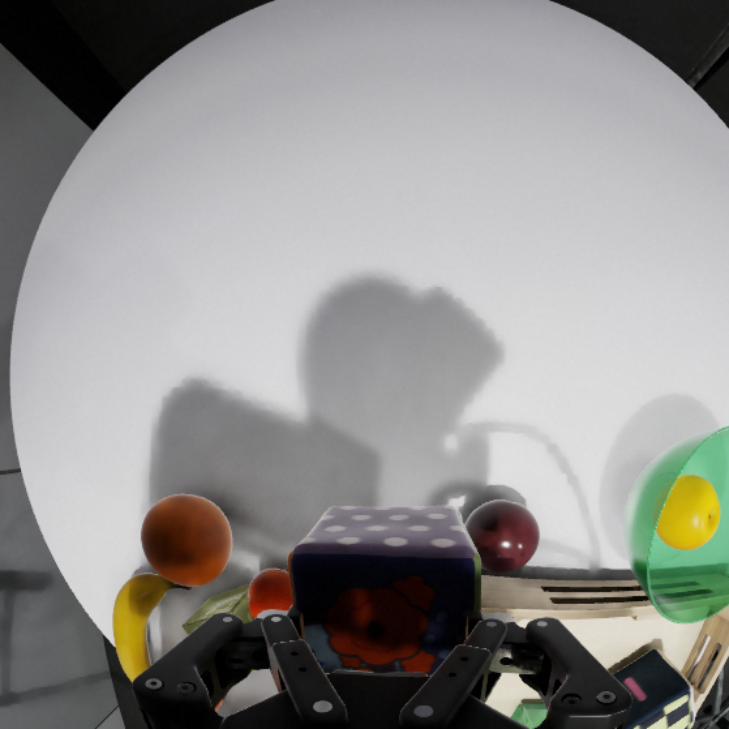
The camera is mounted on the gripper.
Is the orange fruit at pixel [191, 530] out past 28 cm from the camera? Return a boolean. False
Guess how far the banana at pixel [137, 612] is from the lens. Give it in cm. Around 24.6 cm.
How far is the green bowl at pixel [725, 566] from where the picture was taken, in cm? Around 17.6 cm.
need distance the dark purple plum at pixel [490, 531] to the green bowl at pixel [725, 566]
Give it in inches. Around 8.9 in.
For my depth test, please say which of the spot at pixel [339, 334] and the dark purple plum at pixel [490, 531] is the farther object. The spot at pixel [339, 334].
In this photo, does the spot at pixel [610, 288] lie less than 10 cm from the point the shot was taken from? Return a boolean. False
